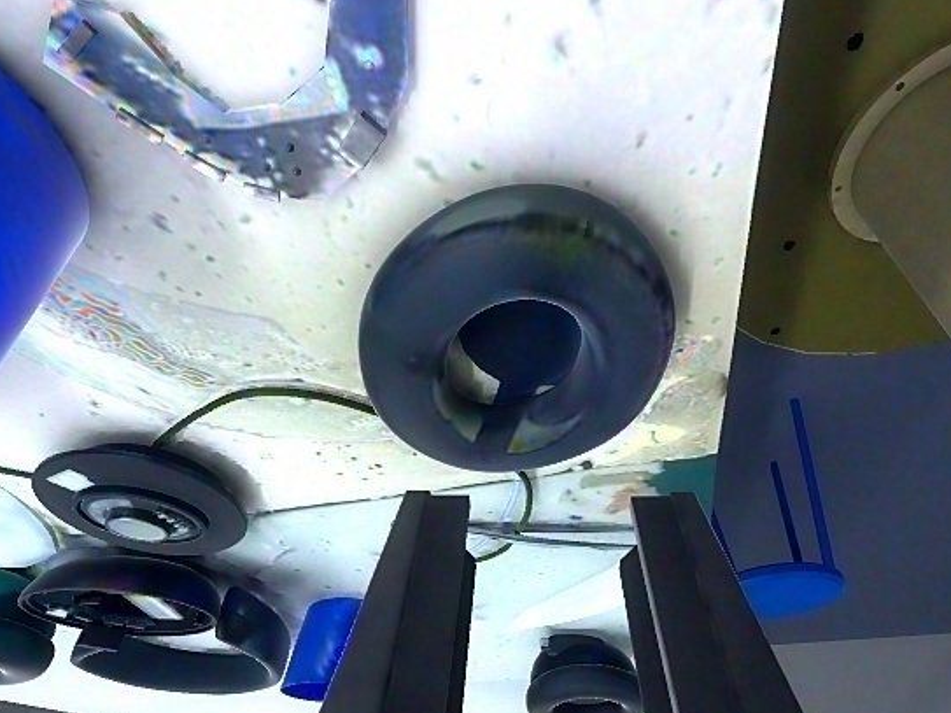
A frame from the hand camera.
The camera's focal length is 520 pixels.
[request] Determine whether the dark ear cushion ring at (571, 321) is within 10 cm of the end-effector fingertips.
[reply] yep
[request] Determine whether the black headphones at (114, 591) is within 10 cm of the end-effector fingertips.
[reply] nope
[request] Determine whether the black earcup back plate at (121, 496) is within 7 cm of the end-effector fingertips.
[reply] nope
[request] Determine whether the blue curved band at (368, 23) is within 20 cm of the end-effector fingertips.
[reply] yep
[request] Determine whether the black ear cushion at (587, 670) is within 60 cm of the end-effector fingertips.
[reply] yep
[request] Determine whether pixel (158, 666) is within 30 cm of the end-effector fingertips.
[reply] nope
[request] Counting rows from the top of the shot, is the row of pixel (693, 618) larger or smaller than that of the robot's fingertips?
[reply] larger
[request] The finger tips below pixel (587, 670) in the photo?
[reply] nope
